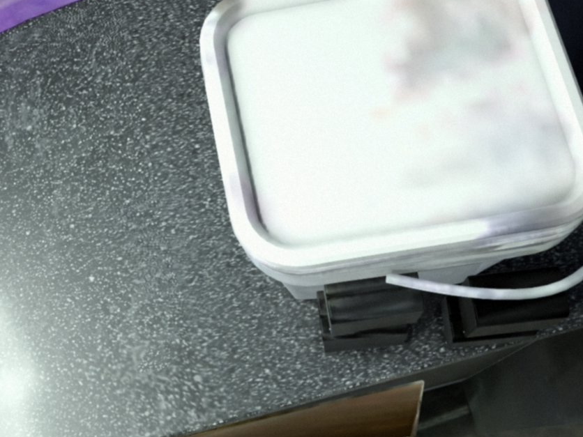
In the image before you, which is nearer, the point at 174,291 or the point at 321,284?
the point at 321,284

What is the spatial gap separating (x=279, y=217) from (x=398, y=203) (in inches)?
2.78

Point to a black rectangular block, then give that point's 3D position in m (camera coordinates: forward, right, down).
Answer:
[456, 337], at (0.607, 0.135, 0.098)

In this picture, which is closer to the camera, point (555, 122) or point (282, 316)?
point (555, 122)

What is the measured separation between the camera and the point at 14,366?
2.164 feet

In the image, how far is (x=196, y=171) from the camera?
70.6cm

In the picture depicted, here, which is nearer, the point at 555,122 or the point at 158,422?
the point at 555,122

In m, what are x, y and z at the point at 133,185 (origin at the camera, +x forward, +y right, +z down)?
(0.705, -0.150, -0.031)

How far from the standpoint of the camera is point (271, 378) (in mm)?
643

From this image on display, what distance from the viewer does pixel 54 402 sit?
0.648m

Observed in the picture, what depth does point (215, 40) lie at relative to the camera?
464mm

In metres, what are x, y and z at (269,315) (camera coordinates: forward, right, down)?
(0.660, -0.020, 0.086)

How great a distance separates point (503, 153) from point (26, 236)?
45.7cm

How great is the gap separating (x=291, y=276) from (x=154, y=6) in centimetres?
43.3

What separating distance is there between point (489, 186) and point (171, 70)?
0.406 meters

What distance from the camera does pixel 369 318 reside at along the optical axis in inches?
21.27

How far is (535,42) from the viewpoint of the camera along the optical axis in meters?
0.462

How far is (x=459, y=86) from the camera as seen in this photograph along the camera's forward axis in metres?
0.458
